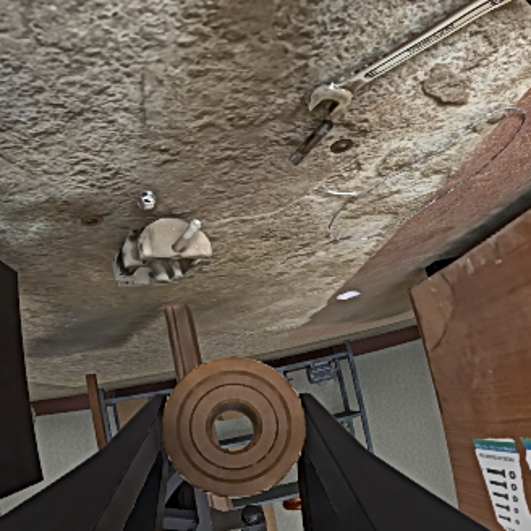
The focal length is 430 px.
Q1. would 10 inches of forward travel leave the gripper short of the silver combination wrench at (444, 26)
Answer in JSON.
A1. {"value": false}

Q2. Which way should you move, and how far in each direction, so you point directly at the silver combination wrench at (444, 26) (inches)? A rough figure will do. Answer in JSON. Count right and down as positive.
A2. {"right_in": 6, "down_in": -5}

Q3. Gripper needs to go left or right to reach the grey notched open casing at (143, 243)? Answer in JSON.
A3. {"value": "left"}

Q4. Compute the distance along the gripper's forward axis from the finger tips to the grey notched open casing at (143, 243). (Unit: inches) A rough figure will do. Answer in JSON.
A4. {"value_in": 13}

